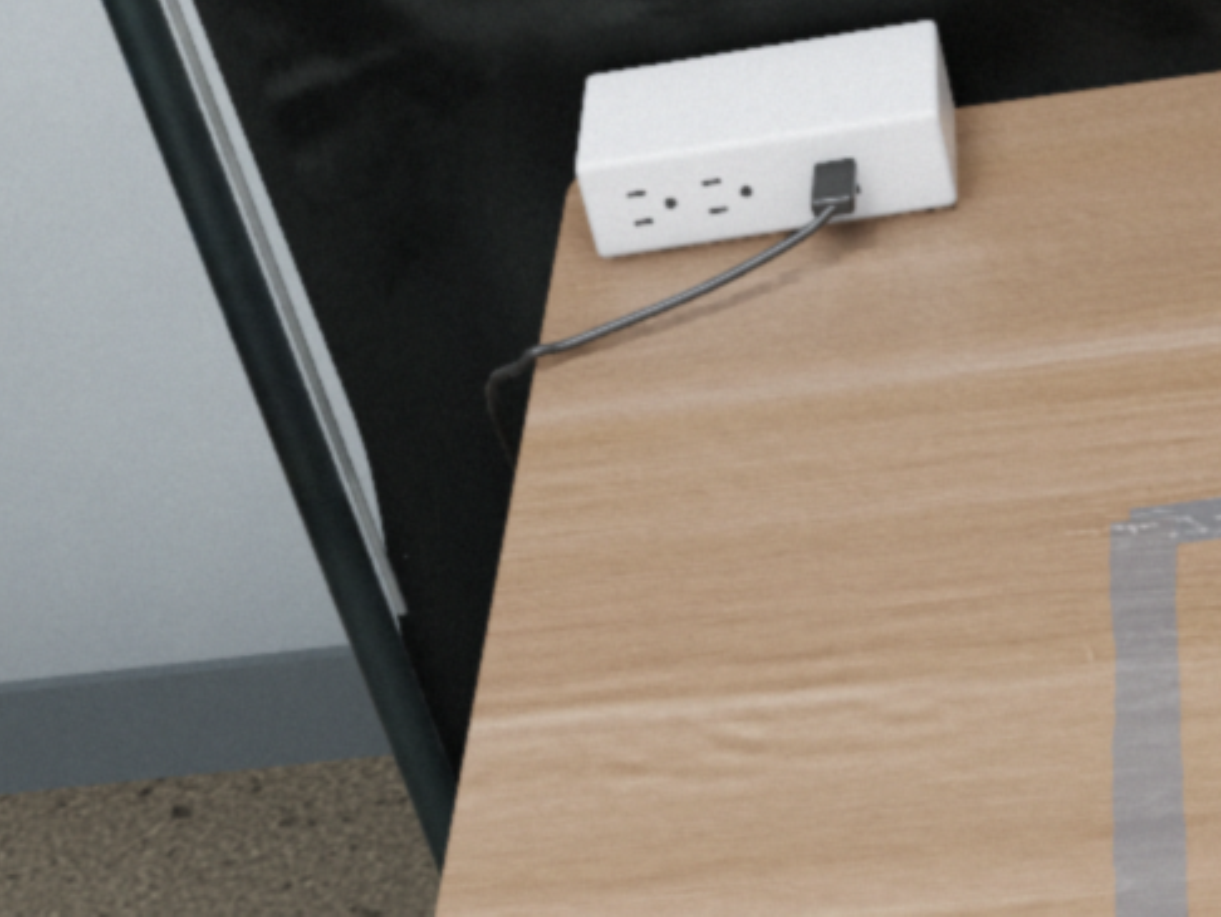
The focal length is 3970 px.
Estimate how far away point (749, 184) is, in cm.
149.4
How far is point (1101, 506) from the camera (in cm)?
131.5
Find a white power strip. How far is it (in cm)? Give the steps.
Position in the image: (739, 106)
Edges: (575, 170), (954, 110)
Size in pixels = sqrt((954 - 575)^2 + (170 - 110)^2) = 384 px
Real size: about 14.4 cm
Distance from the camera = focal length * real size / size in pixels = 3970 * 14.4 / 384 = 148.9 cm
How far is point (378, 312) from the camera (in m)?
1.606
